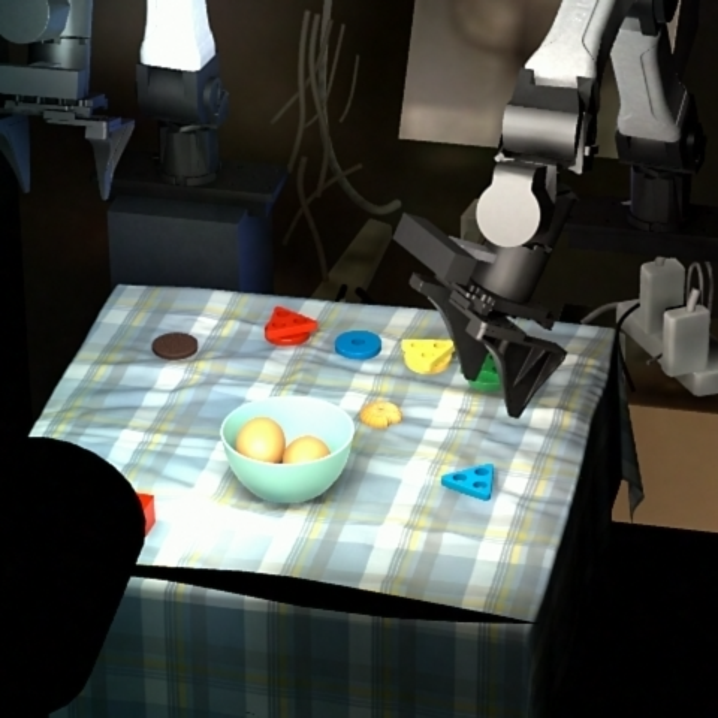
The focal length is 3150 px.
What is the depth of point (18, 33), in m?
2.83
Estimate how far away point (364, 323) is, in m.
3.08
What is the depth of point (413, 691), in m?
2.68
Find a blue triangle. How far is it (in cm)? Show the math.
Pixel: (476, 474)
Opposite edges: (441, 482), (492, 482)
Span in the image = 492 - 441 = 51 px
Physical span ≈ 4.6 cm
Distance from the camera = focal length * physical span / span in the image = 3150 * 4.6 / 51 = 284.1 cm
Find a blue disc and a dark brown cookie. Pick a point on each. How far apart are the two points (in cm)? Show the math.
Blue disc: at (355, 344), depth ≈ 302.1 cm
Dark brown cookie: at (177, 346), depth ≈ 301.3 cm
Difference across the image ≈ 17.0 cm
Depth difference = 302.1 - 301.3 = 0.8 cm
Straight-line distance = sqrt(difference across the image^2 + depth difference^2) = sqrt(17.0^2 + 0.8^2) = 17.0 cm
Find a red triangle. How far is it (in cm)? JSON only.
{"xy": [293, 322], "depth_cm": 303.8}
